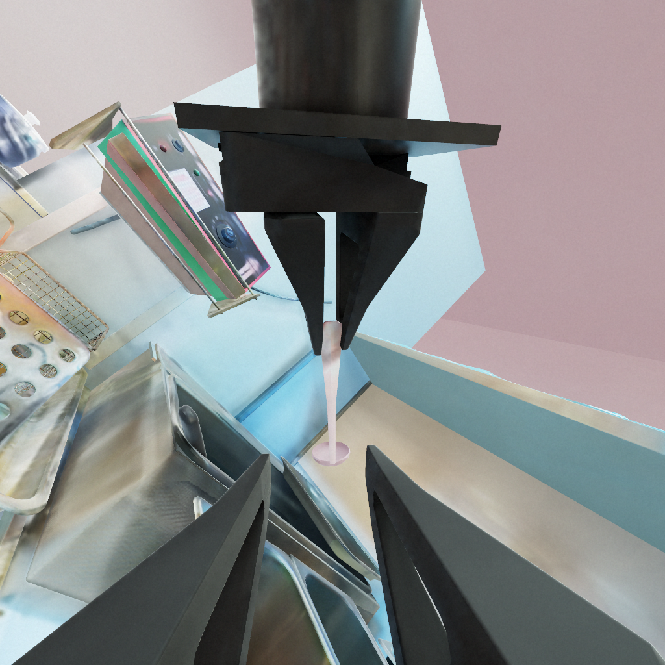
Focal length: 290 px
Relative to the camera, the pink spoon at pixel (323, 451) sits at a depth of 265 millimetres.
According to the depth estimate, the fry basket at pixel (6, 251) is 419 millimetres from the camera.
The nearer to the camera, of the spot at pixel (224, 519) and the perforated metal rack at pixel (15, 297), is the spot at pixel (224, 519).
